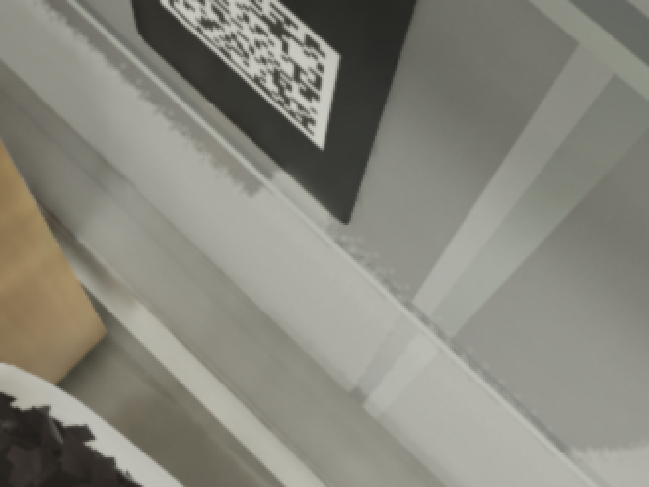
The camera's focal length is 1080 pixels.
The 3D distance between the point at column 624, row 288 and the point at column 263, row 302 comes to 6.6 inches.
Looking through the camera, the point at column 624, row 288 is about 4.6 inches away.
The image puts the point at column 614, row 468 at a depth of 6.5 inches.
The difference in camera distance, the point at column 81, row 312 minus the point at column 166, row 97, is 5.6 inches.
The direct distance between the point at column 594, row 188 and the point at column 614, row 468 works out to 2.9 inches.
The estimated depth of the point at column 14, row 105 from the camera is 11.7 inches.
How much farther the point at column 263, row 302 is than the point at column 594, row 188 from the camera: 6.8 inches.
